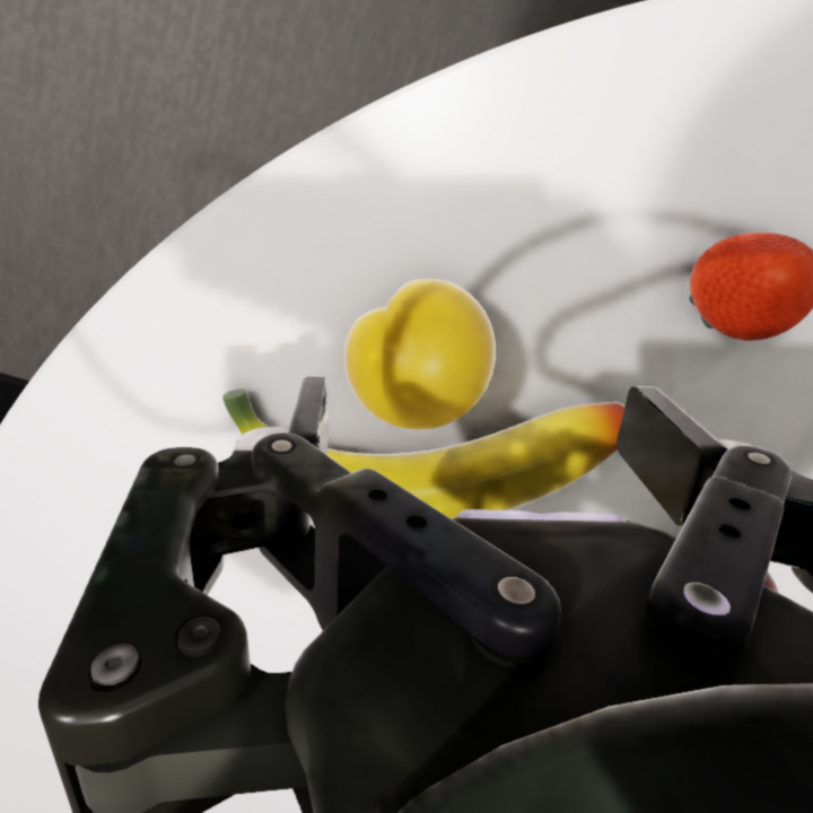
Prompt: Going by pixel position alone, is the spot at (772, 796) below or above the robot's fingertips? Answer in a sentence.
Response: In the image, the spot at (772, 796) is below the robot's fingertips.

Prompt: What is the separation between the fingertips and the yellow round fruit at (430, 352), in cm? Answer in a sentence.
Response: Measured from the fingertips, the yellow round fruit at (430, 352) is 3.2 cm away.

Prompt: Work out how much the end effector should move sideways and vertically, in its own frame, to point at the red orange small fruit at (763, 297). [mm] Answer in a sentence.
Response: In the gripper's frame, pointing the fingers straight at the red orange small fruit at (763, 297) calls for a shift of 113 mm to the right and 19 mm up.

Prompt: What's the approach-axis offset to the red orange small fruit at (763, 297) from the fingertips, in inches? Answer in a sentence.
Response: Counting only the direction the gripper points, the red orange small fruit at (763, 297) is ahead of the jaw tips by 1.6 in.

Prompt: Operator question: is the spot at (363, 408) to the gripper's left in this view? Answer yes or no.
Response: yes

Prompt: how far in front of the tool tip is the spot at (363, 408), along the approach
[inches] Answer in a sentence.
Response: The along-axis distance from the fingertips to the spot at (363, 408) works out to 3.2 in.

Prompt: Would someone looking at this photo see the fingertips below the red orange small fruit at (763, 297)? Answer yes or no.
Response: Yes.

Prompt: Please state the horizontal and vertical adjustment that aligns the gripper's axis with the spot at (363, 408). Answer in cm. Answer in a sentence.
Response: In the gripper's frame, pointing the fingers straight at the spot at (363, 408) calls for a shift of 3.3 cm to the left and 4.7 cm down.

